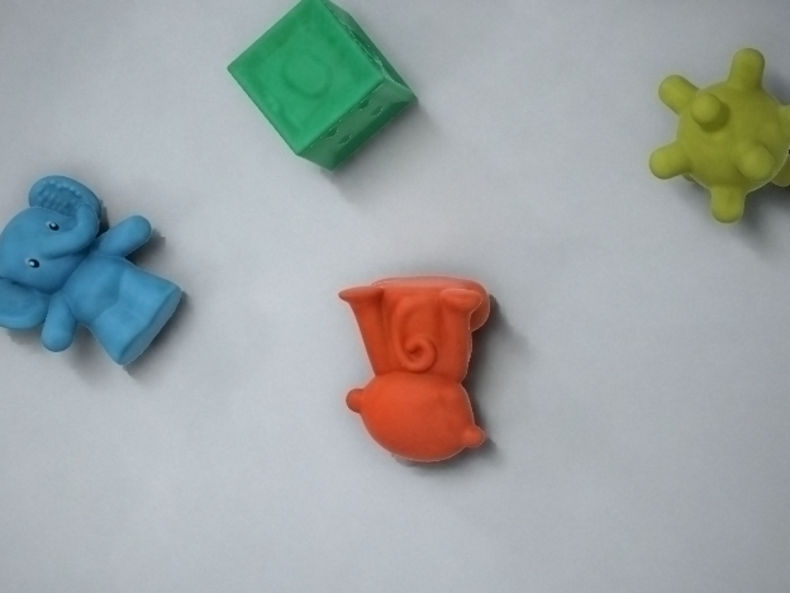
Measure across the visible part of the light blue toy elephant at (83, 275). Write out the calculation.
Physical span ≈ 8.9 cm
Endpoints: (0, 234), (168, 318)
Apparent span = √((168 - 0)² + (318 - 234)²) = 188 px
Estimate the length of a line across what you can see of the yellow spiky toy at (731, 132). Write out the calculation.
Physical span ≈ 6.3 cm
Endpoints: (653, 174), (783, 105)
Apparent span = √((783 - 653)² + (174 - 105)²) = 147 px
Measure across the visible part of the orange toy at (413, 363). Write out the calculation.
Physical span ≈ 8.3 cm
Endpoints: (413, 276), (413, 459)
Apparent span = 459 - 276 = 183 px
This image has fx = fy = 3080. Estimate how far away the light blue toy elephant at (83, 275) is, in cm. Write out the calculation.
Depth = focal length · physical span / apparent span = 3080 · 8.9 / 188 = 145.8 cm
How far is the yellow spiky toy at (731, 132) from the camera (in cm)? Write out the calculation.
Depth = focal length · physical span / apparent span = 3080 · 6.3 / 147 = 132.0 cm
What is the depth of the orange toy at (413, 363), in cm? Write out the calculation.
Depth = focal length · physical span / apparent span = 3080 · 8.3 / 183 = 139.7 cm
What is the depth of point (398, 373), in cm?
138.3
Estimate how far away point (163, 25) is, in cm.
146.5
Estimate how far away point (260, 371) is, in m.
1.436
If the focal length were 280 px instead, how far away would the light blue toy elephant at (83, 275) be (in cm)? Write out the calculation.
Depth = focal length · physical span / apparent span = 280 · 8.9 / 188 = 13.3 cm
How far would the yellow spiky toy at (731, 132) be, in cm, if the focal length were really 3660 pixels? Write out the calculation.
Depth = focal length · physical span / apparent span = 3660 · 6.3 / 147 = 156.9 cm
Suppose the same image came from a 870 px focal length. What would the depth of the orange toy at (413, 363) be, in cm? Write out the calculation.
Depth = focal length · physical span / apparent span = 870 · 8.3 / 183 = 39.5 cm
